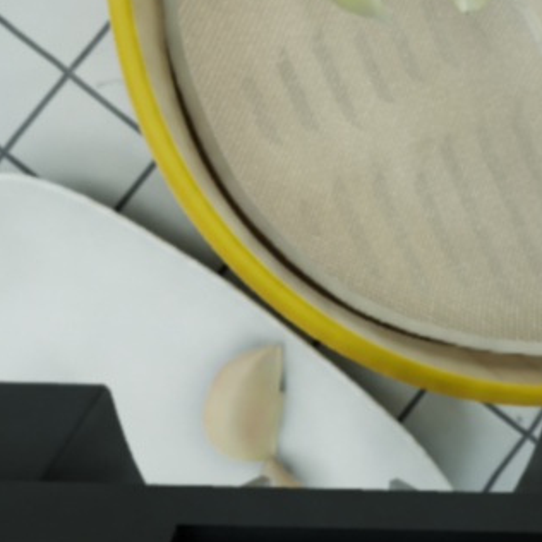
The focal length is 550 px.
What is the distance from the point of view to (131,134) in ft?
0.71

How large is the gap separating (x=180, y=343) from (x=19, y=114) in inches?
4.27

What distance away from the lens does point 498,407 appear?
0.23 metres

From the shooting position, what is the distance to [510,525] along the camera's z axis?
0.04m

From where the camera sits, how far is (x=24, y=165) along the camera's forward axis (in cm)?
22.1

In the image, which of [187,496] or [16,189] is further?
[16,189]

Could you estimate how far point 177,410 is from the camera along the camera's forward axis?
0.23 m

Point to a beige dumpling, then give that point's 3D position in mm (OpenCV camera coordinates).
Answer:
(244, 393), at (-8, 43, 203)

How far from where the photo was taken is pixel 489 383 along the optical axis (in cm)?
15.1

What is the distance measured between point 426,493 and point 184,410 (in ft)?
0.64

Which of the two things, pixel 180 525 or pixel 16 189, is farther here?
pixel 16 189

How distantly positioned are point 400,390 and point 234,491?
7.75 inches

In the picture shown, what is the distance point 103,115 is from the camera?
0.711 feet

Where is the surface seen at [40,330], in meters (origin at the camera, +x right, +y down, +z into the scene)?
(-0.086, 0.021, 0.224)

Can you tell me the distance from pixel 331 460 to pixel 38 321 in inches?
4.94

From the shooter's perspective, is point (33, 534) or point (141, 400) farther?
point (141, 400)

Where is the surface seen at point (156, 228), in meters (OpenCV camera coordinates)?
(-0.044, -0.017, 0.222)

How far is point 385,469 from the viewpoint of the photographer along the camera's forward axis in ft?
0.71
